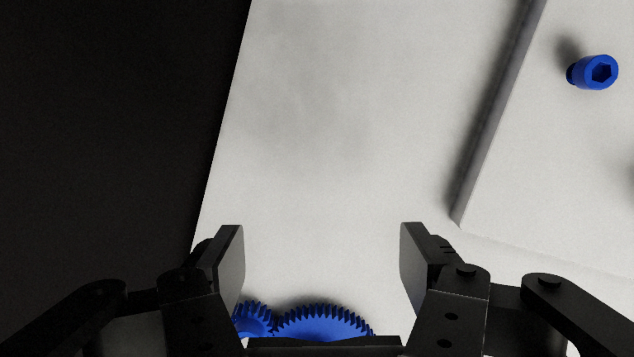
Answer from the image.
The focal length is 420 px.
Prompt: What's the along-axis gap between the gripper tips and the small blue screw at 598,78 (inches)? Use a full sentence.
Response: Projected onto the approach axis, the distance from the fingertips to the small blue screw at 598,78 comes to 0.9 in.

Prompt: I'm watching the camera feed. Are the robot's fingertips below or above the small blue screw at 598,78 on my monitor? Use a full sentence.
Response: In the shot, the robot's fingertips are below the small blue screw at 598,78.

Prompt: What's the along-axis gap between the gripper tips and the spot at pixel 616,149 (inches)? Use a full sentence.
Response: Projected onto the approach axis, the distance from the fingertips to the spot at pixel 616,149 comes to 1.2 in.

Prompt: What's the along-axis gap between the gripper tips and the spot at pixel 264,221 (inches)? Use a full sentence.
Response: Projected onto the approach axis, the distance from the fingertips to the spot at pixel 264,221 comes to 1.8 in.

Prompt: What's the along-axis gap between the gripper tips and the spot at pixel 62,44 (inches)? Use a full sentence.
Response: Projected onto the approach axis, the distance from the fingertips to the spot at pixel 62,44 comes to 2.1 in.

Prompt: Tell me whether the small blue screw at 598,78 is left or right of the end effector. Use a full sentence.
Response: To reach the small blue screw at 598,78, the hand has to go right.

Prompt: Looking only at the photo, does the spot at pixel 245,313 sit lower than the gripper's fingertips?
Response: Yes.

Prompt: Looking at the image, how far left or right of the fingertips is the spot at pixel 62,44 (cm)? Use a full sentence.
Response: To line the gripper up with the spot at pixel 62,44, it needs to move 11.5 cm left.

